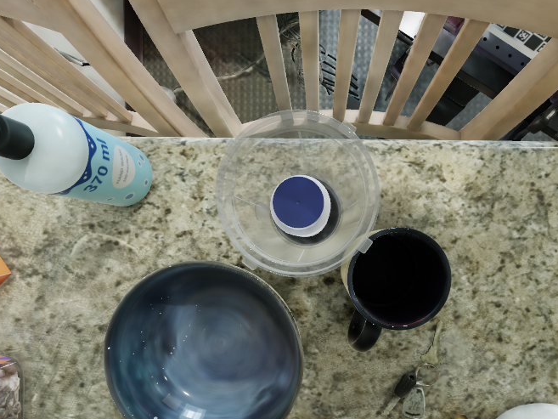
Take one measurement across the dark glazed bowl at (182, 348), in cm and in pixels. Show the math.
Real span ≈ 18.8 cm
Edges: (103, 349), (303, 368)
Span in pixels = √((303 - 103)² + (368 - 349)²) = 201 px
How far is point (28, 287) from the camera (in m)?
0.361
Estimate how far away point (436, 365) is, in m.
0.356
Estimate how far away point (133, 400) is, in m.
0.312
